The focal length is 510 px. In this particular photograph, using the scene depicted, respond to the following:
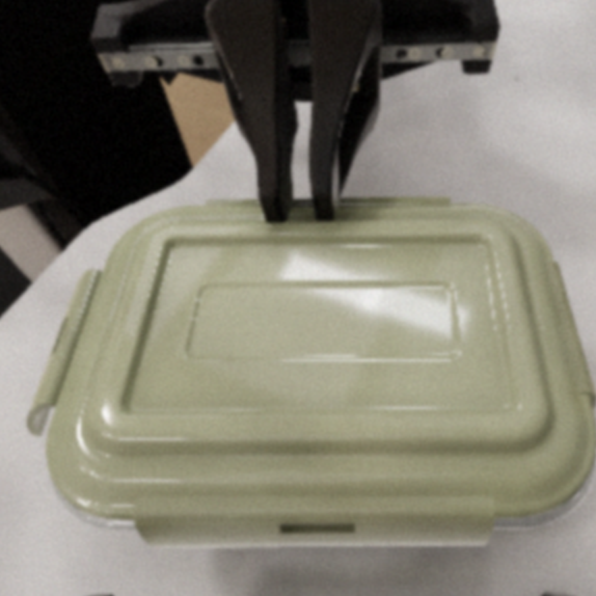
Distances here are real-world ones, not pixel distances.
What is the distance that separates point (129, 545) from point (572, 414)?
14.2 centimetres

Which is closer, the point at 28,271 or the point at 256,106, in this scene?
the point at 256,106

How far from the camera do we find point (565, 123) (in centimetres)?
26.7

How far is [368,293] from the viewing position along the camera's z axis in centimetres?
14.5

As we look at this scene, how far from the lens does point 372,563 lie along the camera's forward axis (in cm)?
15.6

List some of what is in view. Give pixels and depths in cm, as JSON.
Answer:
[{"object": "green lid", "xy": [447, 378], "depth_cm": 12.6}]

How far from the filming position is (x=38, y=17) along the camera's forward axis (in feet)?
1.436

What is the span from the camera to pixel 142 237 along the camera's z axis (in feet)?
0.558

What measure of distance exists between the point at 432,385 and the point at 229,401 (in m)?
0.051

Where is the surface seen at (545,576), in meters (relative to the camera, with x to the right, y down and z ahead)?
(0.078, 0.087, 0.146)

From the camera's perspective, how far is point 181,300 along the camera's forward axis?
15.2 cm

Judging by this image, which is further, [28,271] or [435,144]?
[28,271]

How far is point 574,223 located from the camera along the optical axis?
0.741 ft

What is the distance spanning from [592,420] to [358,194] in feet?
0.531

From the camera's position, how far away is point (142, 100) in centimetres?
55.6

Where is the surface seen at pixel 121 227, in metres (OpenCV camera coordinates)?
(-0.079, -0.032, 0.257)

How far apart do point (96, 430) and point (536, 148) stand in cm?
24.3
